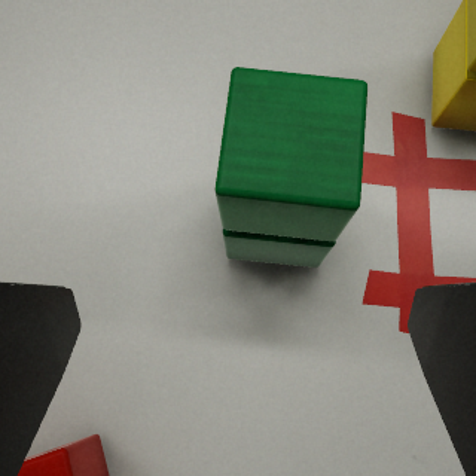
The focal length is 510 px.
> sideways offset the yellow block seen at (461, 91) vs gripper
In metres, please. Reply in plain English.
The horizontal offset in the image from the tool tip to the yellow block seen at (461, 91) is 0.104 m right.
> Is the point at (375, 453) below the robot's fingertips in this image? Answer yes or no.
Yes.
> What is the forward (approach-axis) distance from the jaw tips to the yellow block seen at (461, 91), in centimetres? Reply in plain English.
In the gripper's forward direction, the gap from the tips to the yellow block seen at (461, 91) measures 16.1 cm.
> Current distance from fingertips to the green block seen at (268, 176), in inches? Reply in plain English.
The straight-line distance between the gripper tips and the green block seen at (268, 176) is 2.8 in.
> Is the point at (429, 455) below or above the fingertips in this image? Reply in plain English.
The point at (429, 455) appears below the fingertips in the image.
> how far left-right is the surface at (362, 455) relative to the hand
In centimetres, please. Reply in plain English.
The lateral shift required before the jaws line up with the surface at (362, 455) is 5.4 cm right.
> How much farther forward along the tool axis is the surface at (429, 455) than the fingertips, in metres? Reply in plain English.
To be level with the surface at (429, 455), the gripper must still advance 0.056 m.
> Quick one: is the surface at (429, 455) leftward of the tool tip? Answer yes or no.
no
